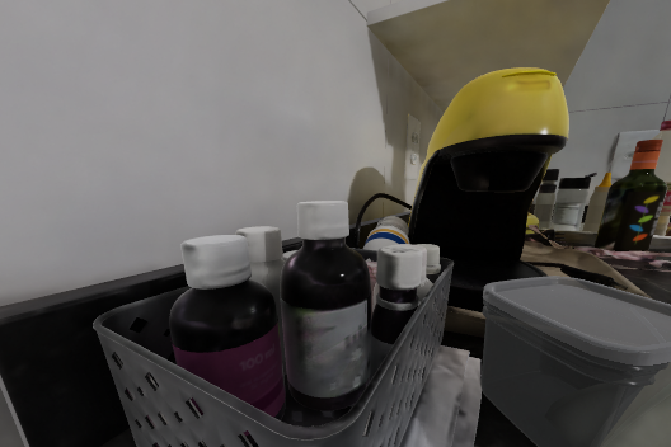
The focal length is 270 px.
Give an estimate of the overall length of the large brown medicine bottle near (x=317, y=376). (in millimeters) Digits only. 116
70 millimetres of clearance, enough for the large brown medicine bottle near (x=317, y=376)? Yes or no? yes
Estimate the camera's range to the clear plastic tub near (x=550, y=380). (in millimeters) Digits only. 131
